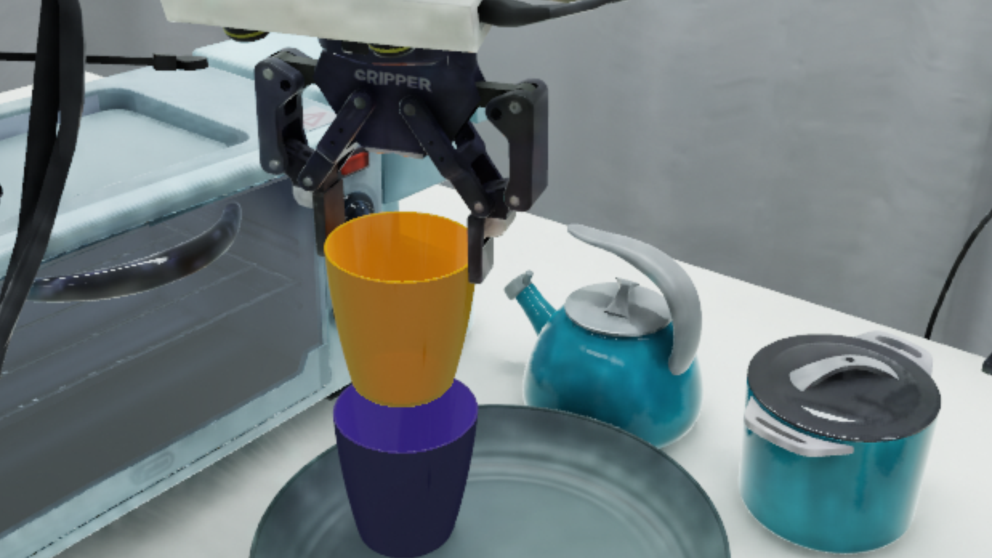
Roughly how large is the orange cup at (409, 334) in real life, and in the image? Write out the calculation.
True span ≈ 10.4 cm
Edges: (390, 211), (421, 405)
Span in the image = √((421 − 390)² + (405 − 211)²) = 196 px
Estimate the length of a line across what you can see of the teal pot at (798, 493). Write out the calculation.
True span ≈ 10.4 cm
Edges: (740, 459), (919, 490)
Span in the image = √((919 − 740)² + (490 − 459)²) = 182 px
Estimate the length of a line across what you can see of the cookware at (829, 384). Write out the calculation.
True span ≈ 11.1 cm
Edges: (748, 368), (940, 407)
Span in the image = √((940 − 748)² + (407 − 368)²) = 196 px
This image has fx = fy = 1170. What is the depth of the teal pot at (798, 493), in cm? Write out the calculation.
Depth = focal length × true span ÷ span in the image = 1170 × 10.4 ÷ 182 = 66.9 cm
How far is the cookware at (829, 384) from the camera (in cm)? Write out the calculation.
Depth = focal length × true span ÷ span in the image = 1170 × 11.1 ÷ 196 = 66.3 cm
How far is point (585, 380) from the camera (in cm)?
74.3
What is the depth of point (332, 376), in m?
0.75
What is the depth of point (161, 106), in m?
0.73
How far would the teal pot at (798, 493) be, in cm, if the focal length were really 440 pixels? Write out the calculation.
Depth = focal length × true span ÷ span in the image = 440 × 10.4 ÷ 182 = 25.1 cm
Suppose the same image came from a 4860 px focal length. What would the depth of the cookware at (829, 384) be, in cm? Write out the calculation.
Depth = focal length × true span ÷ span in the image = 4860 × 11.1 ÷ 196 = 275.2 cm
